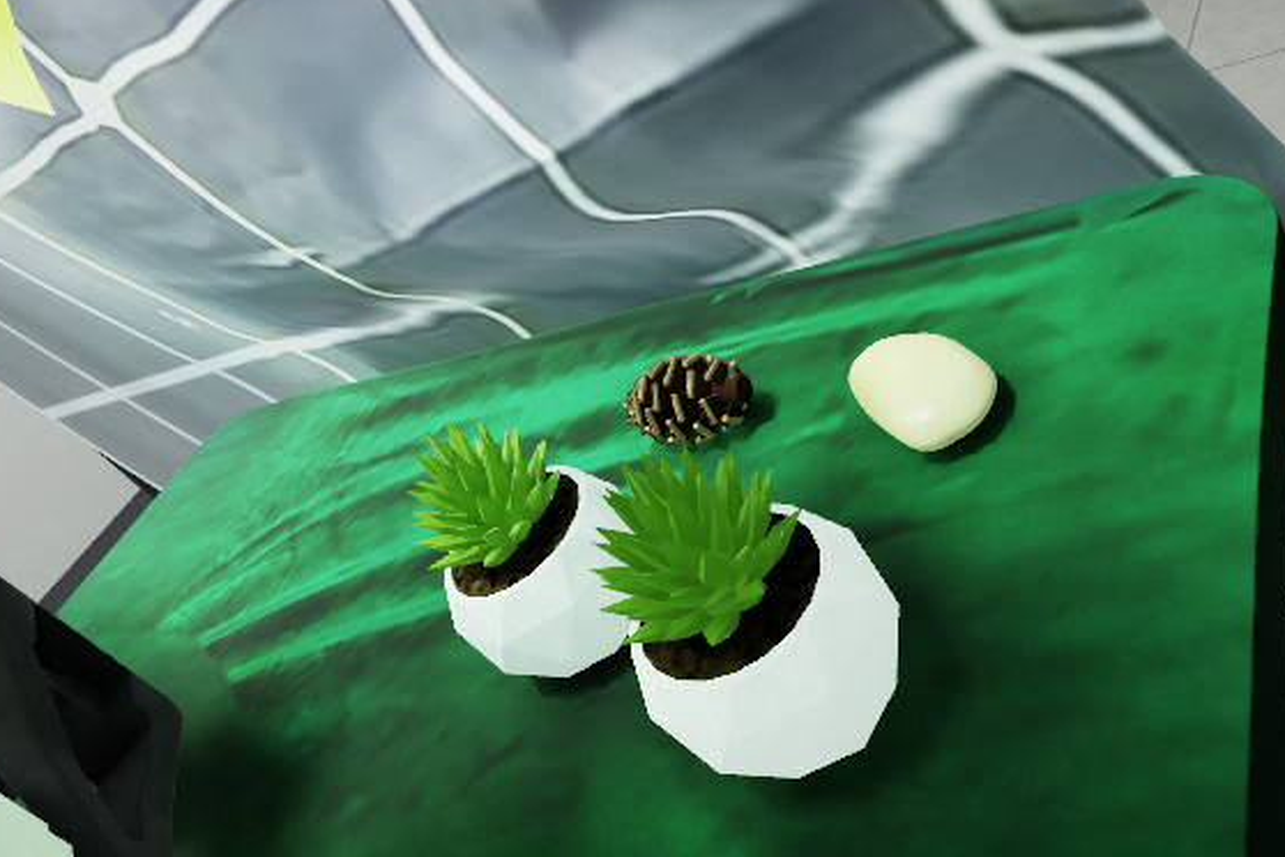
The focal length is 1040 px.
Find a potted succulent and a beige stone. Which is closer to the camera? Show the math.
Potted succulent: at (781, 648), depth ≈ 21.7 cm
Beige stone: at (894, 383), depth ≈ 30.2 cm
Comparison: 21.7 < 30.2
Closer: potted succulent
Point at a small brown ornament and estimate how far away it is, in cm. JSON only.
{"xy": [682, 402], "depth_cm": 35.3}
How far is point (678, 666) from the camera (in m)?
0.229
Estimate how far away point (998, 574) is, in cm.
25.2
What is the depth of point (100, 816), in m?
0.184
